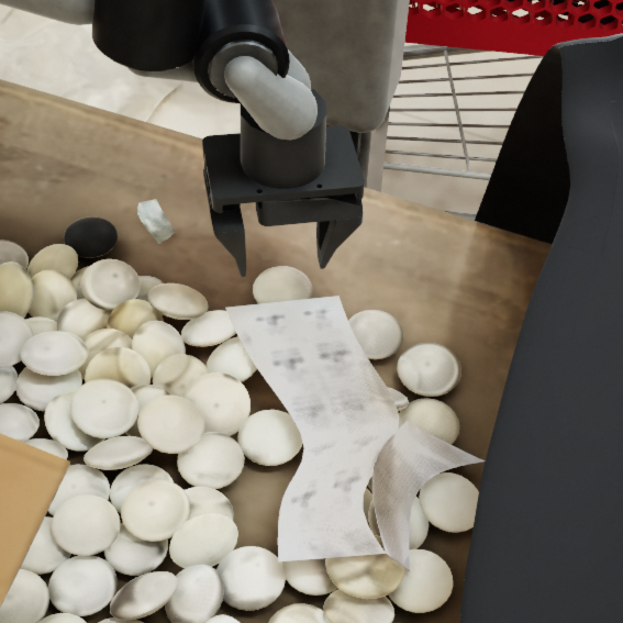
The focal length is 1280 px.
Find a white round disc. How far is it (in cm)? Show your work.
Pixel: (208, 542)
Opposite edges: (170, 541), (237, 538)
Apparent size = sqrt((237 - 170)^2 + (541 - 538)^2) = 67 px
Real size ≈ 4.3 cm
Distance from the camera = focal length * real size / apparent size = 1280 * 4.3 / 67 = 82.1 cm
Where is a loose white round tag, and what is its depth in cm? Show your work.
Pixel: (266, 289)
Opposite edges: (252, 286), (309, 280)
Apparent size = sqrt((309 - 252)^2 + (286 - 280)^2) = 57 px
Real size ≈ 4.3 cm
Distance from the camera = focal length * real size / apparent size = 1280 * 4.3 / 57 = 96.6 cm
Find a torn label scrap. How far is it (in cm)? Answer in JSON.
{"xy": [151, 209], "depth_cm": 102.3}
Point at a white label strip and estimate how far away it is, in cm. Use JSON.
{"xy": [356, 398], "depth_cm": 88.7}
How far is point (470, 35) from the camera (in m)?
1.526
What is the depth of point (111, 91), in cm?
214.1
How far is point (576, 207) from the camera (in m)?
0.745
